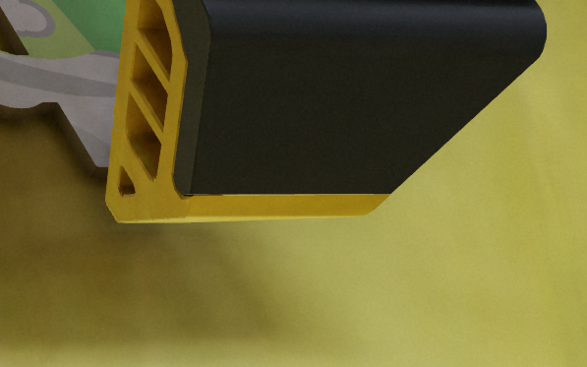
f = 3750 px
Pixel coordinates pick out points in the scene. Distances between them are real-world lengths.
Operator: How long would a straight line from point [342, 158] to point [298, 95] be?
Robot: The distance is about 1.9 centimeters.
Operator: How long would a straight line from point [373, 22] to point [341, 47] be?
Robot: The distance is about 0.6 centimeters.
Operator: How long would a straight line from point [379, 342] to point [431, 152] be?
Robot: The distance is about 4.2 centimeters.
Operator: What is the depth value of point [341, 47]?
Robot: 52.0 centimeters from the camera.
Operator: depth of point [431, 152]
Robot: The camera is 54.8 centimeters from point [431, 152].
